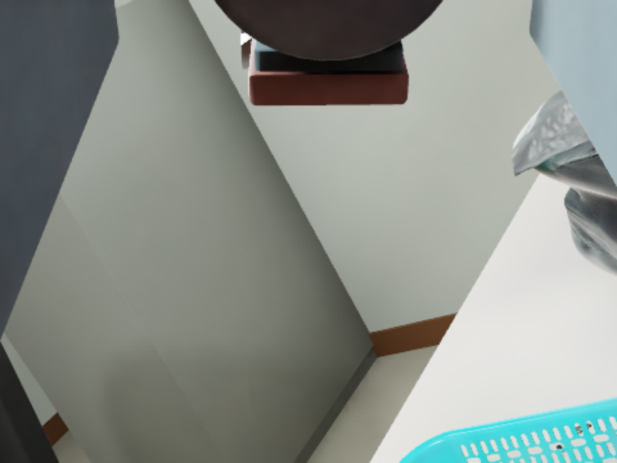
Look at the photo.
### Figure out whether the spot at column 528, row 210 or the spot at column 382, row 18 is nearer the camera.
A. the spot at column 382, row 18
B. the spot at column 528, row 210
A

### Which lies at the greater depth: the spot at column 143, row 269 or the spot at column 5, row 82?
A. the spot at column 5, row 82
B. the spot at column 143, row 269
B

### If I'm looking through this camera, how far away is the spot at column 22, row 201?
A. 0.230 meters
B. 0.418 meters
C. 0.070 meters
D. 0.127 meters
C

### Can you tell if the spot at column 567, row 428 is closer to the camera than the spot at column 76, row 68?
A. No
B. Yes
A

